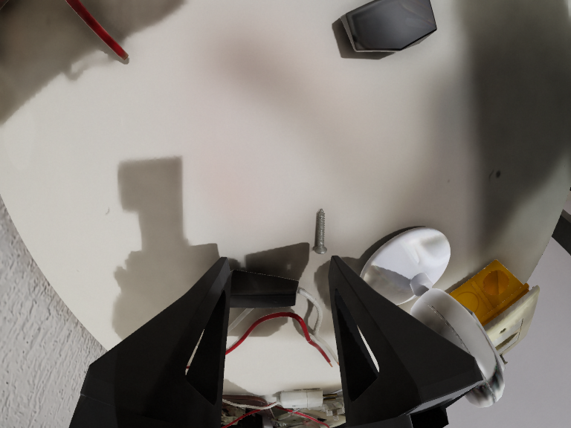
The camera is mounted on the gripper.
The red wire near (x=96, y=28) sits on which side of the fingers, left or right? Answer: left
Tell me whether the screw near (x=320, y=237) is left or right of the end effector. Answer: right
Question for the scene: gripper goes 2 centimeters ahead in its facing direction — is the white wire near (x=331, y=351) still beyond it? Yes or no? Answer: no
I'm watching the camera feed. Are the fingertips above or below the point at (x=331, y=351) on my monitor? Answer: above
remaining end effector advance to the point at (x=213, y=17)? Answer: ~2.7 centimeters
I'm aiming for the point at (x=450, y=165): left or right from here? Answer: right
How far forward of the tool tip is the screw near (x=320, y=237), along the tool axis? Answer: ~1.7 centimeters
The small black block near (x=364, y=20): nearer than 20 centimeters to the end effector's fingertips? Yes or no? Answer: yes
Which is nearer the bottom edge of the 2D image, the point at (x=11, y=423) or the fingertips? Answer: the point at (x=11, y=423)
